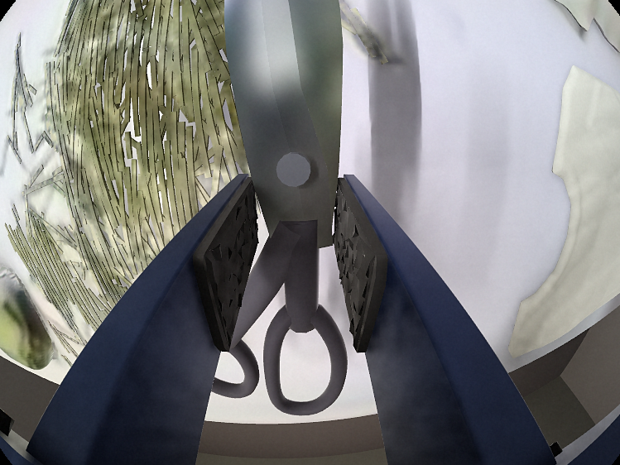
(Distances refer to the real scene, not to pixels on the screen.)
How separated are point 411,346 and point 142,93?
19.5 cm

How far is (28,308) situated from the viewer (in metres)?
0.19

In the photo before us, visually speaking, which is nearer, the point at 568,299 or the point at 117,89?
the point at 117,89

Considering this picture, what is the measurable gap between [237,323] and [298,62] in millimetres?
97

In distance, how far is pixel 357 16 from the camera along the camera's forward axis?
125mm

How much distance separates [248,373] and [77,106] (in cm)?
22.7

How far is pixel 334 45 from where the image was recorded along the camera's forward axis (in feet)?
0.20

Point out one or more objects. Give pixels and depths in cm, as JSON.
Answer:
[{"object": "black handled scissors", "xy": [282, 135], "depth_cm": 7.2}]

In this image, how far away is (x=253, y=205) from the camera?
0.276 ft

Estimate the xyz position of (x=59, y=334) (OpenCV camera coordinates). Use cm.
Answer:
(-34.6, 13.9, 21.9)

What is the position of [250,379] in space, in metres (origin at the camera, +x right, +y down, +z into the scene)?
(-0.032, 0.078, 0.121)

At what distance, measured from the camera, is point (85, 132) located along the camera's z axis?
0.14 meters

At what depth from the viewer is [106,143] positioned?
141mm

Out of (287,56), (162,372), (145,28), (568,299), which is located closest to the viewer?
(162,372)

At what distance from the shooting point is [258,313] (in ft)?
0.32

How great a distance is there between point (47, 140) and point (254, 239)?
0.23 metres

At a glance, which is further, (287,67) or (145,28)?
(145,28)

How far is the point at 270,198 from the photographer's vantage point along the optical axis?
80 millimetres
